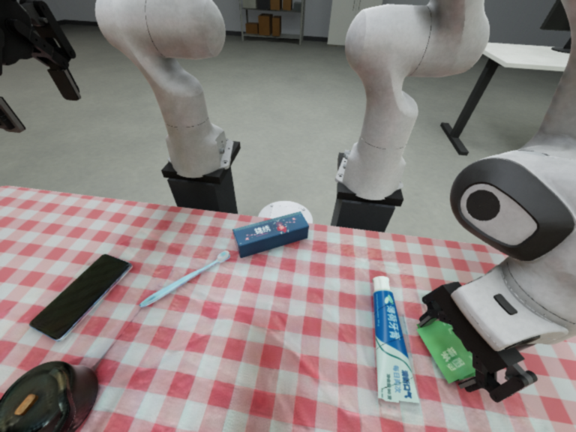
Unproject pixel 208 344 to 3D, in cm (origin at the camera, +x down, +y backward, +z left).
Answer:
(21.2, -41.6, 13.2)

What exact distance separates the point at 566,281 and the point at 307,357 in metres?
0.33

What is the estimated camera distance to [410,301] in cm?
48.2

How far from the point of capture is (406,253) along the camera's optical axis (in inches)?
22.18

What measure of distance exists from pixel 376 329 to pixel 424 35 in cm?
50.4

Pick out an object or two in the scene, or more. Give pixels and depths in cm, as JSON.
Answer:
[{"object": "black smartphone", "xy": [64, 322], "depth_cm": 42.5}, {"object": "light blue toothbrush", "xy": [184, 279], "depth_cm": 49.0}, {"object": "dark blue box", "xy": [295, 229], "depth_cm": 54.5}]

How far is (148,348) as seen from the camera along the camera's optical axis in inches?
16.11

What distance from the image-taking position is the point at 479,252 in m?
0.57

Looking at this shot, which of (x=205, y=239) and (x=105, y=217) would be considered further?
(x=105, y=217)

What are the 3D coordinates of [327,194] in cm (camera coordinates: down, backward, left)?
(-15.4, -182.0, -28.4)

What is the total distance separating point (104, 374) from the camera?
1.252ft

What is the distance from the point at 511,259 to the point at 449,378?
0.749 feet

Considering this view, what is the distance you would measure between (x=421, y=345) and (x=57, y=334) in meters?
0.60

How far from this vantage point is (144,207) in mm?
639

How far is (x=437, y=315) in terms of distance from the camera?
39.4 cm

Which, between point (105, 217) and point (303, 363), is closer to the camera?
point (303, 363)

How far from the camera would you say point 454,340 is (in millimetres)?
424

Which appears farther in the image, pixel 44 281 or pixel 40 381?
pixel 44 281
